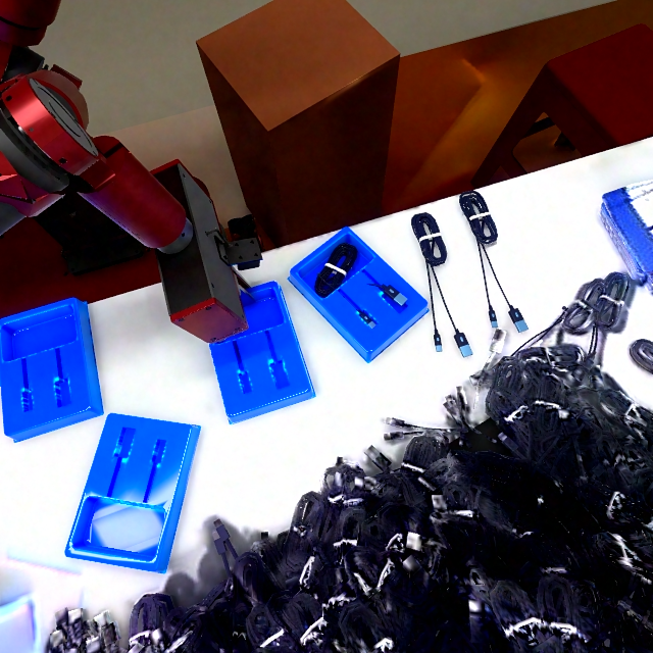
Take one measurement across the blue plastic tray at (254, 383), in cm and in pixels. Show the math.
True size ≈ 9.7 cm
Opposite edges: (214, 364), (297, 337)
Apparent size = √((297 − 214)² + (364 − 337)²) = 87 px
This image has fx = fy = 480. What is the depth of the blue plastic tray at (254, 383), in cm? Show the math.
Depth = focal length × true size ÷ apparent size = 480 × 9.7 ÷ 87 = 53.5 cm
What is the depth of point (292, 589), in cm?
41.8
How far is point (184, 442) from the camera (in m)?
0.50
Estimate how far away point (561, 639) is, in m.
0.35
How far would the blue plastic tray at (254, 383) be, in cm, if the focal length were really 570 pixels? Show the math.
Depth = focal length × true size ÷ apparent size = 570 × 9.7 ÷ 87 = 63.6 cm
